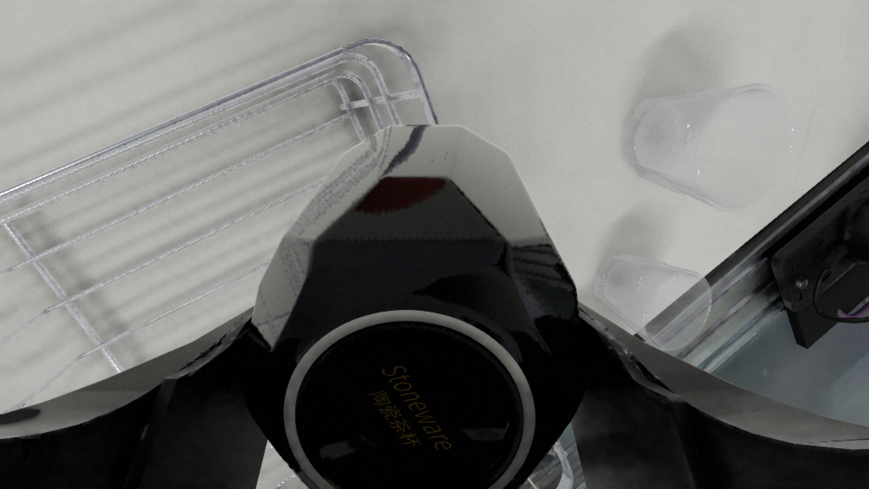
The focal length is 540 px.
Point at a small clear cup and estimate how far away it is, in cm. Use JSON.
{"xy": [671, 294], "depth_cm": 43.9}
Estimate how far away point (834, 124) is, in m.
0.504
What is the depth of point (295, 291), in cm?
9.9
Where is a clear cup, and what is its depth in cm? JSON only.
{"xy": [673, 138], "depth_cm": 36.7}
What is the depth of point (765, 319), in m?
0.546
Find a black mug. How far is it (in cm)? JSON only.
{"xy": [401, 250], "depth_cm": 9.8}
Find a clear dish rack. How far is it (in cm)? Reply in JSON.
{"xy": [167, 128], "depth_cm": 24.2}
